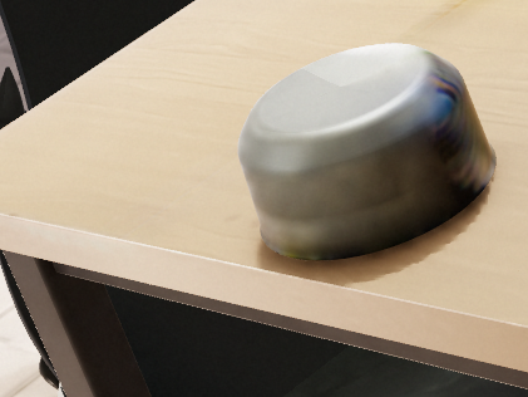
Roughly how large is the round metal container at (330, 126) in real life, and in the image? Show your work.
Physical size ≈ 11.5 cm
Opposite edges: (248, 188), (476, 112)
Size in the image = √((476 - 248)² + (188 - 112)²) = 240 px
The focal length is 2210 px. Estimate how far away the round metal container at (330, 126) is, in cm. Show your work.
Distance from the camera = focal length · physical size / size in the image = 2210 · 11.5 / 240 = 105.9 cm
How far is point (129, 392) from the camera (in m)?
1.335
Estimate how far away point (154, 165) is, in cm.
121.1
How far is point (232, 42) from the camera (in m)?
1.342
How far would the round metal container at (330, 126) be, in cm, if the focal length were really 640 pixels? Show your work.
Distance from the camera = focal length · physical size / size in the image = 640 · 11.5 / 240 = 30.7 cm
